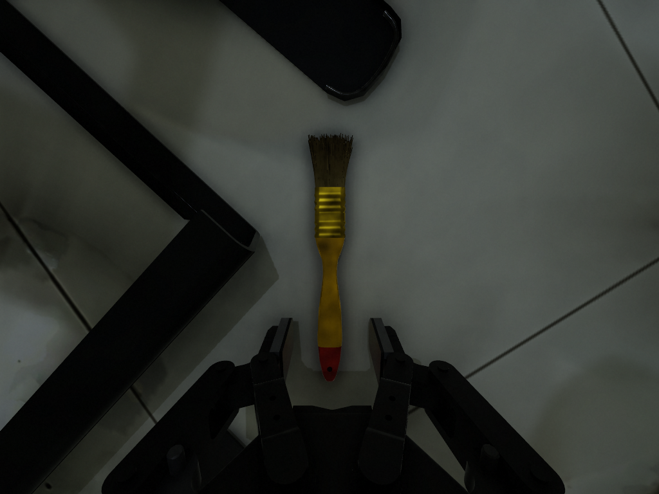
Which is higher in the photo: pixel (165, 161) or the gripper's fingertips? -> pixel (165, 161)
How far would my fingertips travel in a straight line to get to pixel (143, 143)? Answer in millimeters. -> ~177mm
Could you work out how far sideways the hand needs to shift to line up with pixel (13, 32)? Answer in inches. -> left: 8.2in
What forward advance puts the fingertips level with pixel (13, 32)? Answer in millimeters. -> ~59mm
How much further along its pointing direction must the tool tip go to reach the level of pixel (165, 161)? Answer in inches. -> ~1.6in
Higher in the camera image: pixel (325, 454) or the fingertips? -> the fingertips
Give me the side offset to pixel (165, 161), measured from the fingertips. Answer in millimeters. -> left: 112mm
